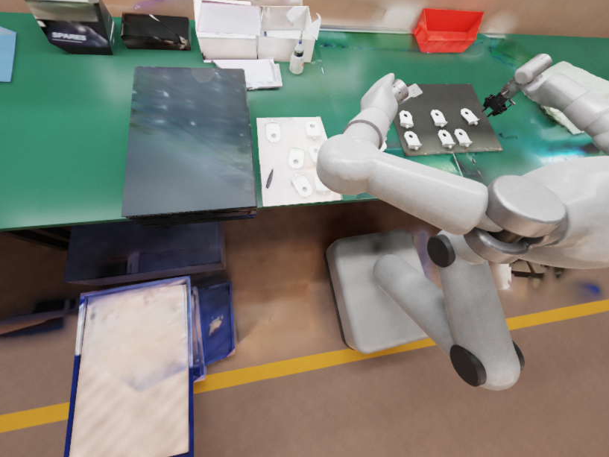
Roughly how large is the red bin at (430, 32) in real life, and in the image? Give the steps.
Real span ≈ 30.8 cm
Opposite edges: (415, 29), (476, 33)
Span in the image = sqrt((476 - 415)^2 + (33 - 29)^2) = 61 px
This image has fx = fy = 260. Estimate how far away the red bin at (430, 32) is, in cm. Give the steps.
Depth = focal length * real span / span in the image = 260 * 30.8 / 61 = 131.3 cm
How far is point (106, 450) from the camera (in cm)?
85.0
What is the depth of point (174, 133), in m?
0.784
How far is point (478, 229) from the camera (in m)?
0.457
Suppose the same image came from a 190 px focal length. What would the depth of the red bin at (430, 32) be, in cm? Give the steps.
Depth = focal length * real span / span in the image = 190 * 30.8 / 61 = 95.9 cm
